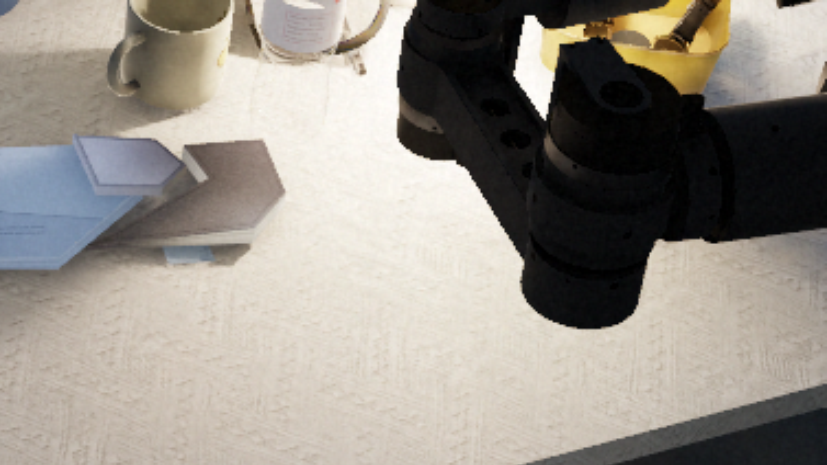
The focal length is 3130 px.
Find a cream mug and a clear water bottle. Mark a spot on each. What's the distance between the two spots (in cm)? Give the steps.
Cream mug: pixel (170, 64), depth ~ 257.7 cm
Clear water bottle: pixel (306, 27), depth ~ 249.8 cm
Offset in the image plane ~ 10.9 cm
Depth offset = 257.7 - 249.8 = 7.9 cm
Total distance = sqrt(offset in the image plane**2 + depth offset**2) = sqrt(10.9**2 + 7.9**2) = 13.5 cm
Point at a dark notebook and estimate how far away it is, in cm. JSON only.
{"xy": [229, 178], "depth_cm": 253.8}
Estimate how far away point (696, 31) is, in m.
2.681
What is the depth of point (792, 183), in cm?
212.2
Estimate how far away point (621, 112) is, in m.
2.067
